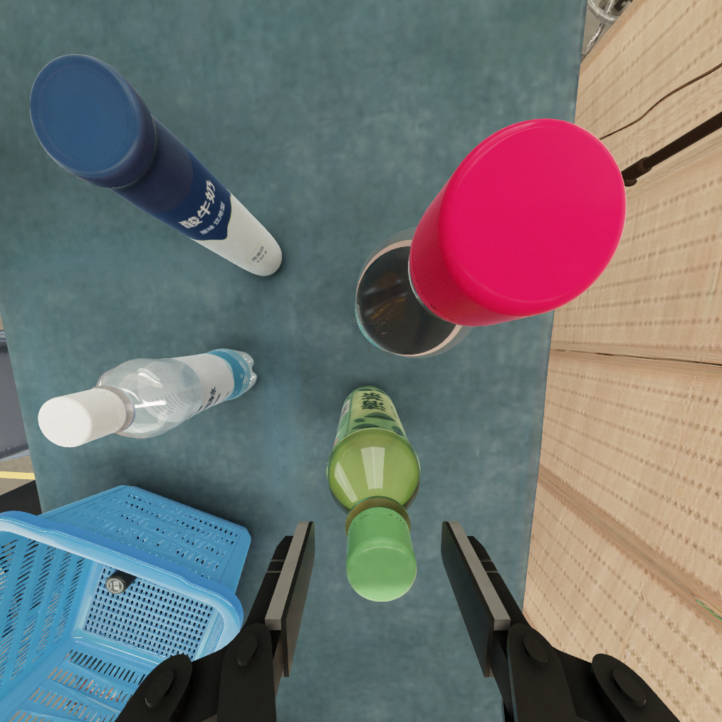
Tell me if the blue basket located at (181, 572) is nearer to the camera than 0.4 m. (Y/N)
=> Y
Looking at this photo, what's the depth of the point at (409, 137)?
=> Approx. 0.247 m
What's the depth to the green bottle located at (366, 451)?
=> Approx. 0.134 m
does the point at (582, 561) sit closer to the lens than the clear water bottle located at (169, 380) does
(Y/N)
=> N
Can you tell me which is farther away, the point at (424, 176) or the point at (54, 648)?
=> The point at (54, 648)
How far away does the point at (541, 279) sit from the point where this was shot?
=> Approx. 0.034 m
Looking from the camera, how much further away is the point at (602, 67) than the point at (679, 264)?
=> Approx. 0.134 m
